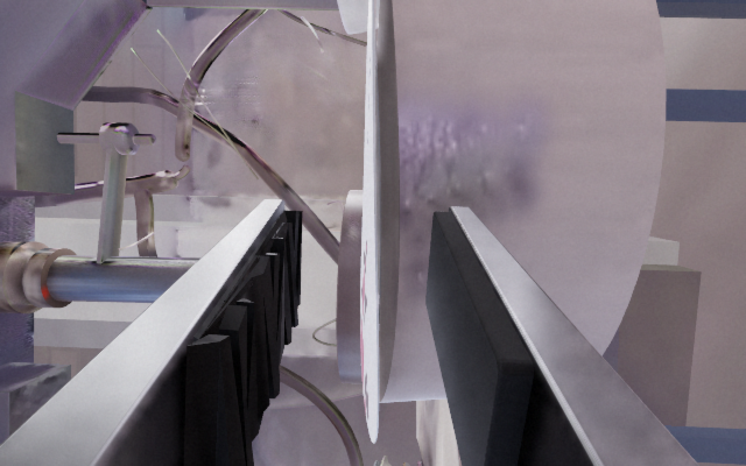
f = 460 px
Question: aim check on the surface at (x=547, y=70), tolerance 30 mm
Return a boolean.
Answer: false

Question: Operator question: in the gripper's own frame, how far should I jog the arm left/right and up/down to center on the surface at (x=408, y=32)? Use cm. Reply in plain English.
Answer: The sideways and vertical offset from the gripper's axis to the surface at (x=408, y=32) is 1.1 cm right and 4.3 cm up.

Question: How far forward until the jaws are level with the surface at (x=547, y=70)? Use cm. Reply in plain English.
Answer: Projected onto the approach axis, the distance from the fingertips to the surface at (x=547, y=70) comes to 5.0 cm.

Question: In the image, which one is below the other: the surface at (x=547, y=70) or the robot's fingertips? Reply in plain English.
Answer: In the image, the robot's fingertips are below the surface at (x=547, y=70).

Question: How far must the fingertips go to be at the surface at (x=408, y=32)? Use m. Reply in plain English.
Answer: The distance separating the surface at (x=408, y=32) from the fingertips is 0.068 m.

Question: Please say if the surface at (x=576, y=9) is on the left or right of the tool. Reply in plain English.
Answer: With the gripper as reference, the surface at (x=576, y=9) sits to the right.

